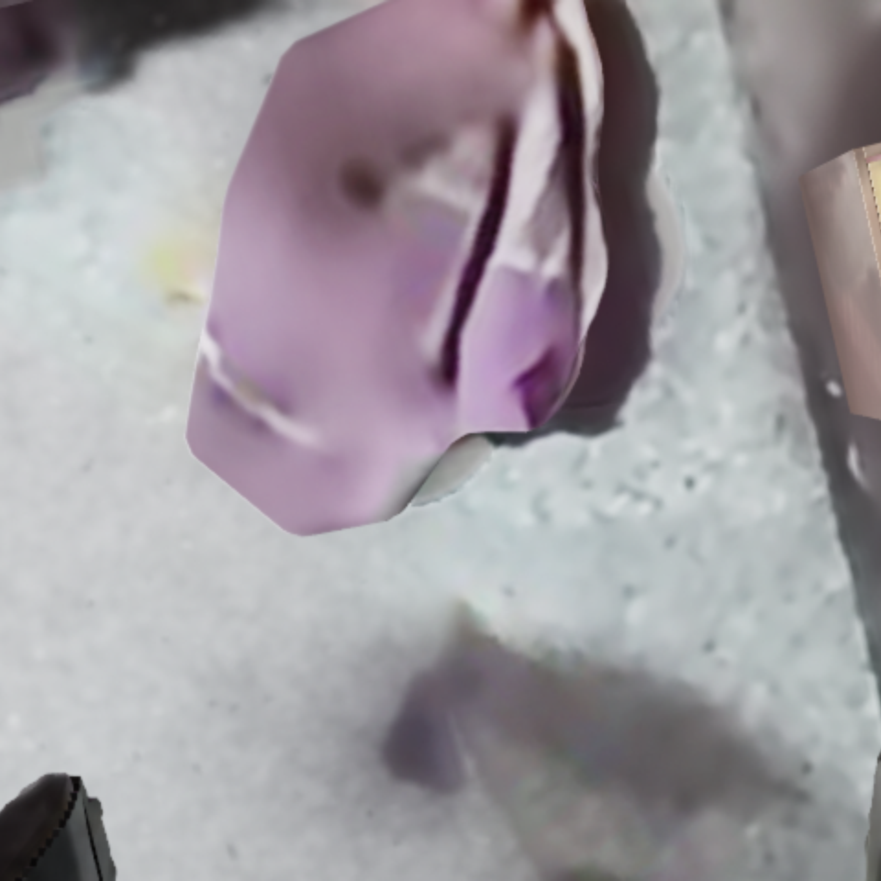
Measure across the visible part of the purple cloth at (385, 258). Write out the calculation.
Physical size ≈ 14.8 cm
Edge pixels: (218, 230), (601, 296)
Size in the image = √((601 − 218)² + (296 − 230)²) = 389 px
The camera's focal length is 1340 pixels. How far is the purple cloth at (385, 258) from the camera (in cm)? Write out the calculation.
Depth = focal length × physical size ÷ size in the image = 1340 × 14.8 ÷ 389 = 51.0 cm
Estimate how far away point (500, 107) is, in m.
0.485
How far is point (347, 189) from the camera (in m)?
0.481
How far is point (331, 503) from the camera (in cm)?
50.6
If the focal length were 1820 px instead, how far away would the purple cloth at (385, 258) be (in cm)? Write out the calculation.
Depth = focal length × physical size ÷ size in the image = 1820 × 14.8 ÷ 389 = 69.2 cm
